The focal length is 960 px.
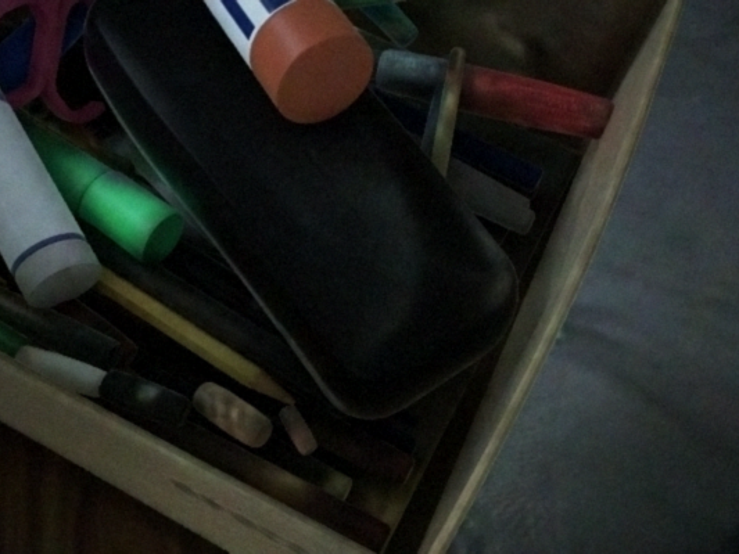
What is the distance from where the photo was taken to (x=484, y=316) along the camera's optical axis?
0.249 meters

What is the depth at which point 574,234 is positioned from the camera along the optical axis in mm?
273

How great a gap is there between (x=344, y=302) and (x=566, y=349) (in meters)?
0.638

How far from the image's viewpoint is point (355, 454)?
0.279 meters

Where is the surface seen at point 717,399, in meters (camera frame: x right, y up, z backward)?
(0.293, -0.103, -0.803)

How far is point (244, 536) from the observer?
0.248m

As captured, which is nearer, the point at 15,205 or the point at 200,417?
the point at 15,205

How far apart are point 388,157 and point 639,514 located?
1.896 ft

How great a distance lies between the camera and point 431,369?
0.246 meters

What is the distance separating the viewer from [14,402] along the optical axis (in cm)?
24.6

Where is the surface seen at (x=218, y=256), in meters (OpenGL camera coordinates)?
(-0.050, 0.007, -0.319)

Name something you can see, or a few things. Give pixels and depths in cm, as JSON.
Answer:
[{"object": "red marker", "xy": [499, 93], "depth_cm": 30.9}, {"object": "white tube", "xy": [57, 247], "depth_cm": 26.4}, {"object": "glue stick", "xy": [300, 50], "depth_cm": 24.0}]

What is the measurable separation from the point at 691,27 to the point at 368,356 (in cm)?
86.7

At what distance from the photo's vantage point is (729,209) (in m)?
0.889

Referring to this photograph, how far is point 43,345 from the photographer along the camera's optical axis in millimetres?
296

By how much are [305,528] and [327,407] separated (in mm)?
70

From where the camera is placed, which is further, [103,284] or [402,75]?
[402,75]

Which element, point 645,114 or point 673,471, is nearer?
point 645,114
